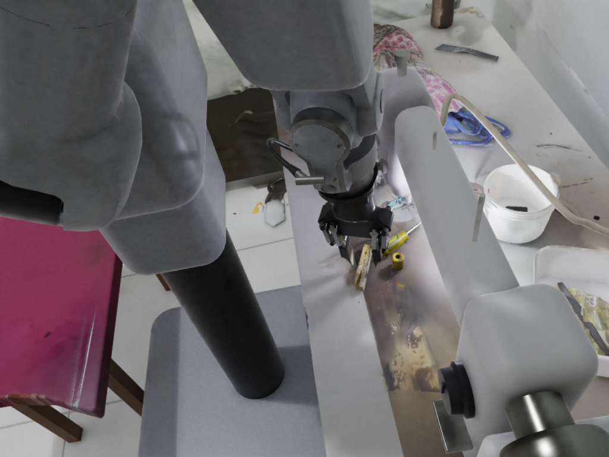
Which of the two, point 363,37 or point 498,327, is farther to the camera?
point 498,327

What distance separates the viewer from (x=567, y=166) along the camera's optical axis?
79.1 centimetres

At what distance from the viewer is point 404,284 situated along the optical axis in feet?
2.276

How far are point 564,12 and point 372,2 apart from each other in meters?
0.619

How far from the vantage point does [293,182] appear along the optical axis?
2.830ft

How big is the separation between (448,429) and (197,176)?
0.372 metres

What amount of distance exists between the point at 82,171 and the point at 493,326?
32.7 cm

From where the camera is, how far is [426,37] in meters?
1.102

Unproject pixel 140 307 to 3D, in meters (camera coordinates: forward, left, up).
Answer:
(1.682, 0.558, -0.268)

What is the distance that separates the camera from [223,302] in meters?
0.846

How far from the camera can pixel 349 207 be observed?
0.564m

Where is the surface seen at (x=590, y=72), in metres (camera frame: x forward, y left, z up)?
(0.891, -0.516, 0.280)

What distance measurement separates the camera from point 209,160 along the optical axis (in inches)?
27.55

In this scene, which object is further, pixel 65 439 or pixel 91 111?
pixel 65 439

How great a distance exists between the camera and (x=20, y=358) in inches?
39.34

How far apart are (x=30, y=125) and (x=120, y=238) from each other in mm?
350

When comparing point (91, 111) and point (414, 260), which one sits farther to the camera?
point (414, 260)
